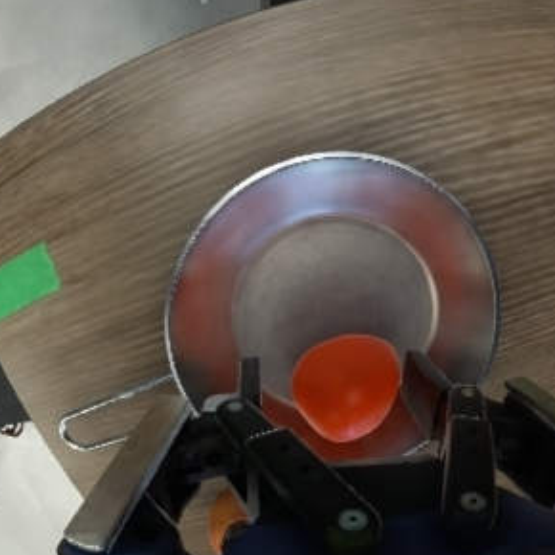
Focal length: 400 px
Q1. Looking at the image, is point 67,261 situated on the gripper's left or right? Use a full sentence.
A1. The lateral correction needed for point 67,261 is to the left.

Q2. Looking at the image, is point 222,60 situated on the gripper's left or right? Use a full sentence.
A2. The lateral correction needed for point 222,60 is to the left.

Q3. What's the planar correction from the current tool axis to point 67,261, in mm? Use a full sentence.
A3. The sideways and vertical offset from the gripper's axis to point 67,261 is 118 mm left and 47 mm up.

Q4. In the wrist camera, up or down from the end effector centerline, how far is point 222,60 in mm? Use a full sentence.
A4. The TCP, moving up or down in the tool frame to center on point 222,60, needs to go 131 mm up.

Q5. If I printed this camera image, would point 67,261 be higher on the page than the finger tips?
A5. Yes.

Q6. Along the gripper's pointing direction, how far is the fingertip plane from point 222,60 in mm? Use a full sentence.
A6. The axial distance from the jaws to point 222,60 is 13 mm.

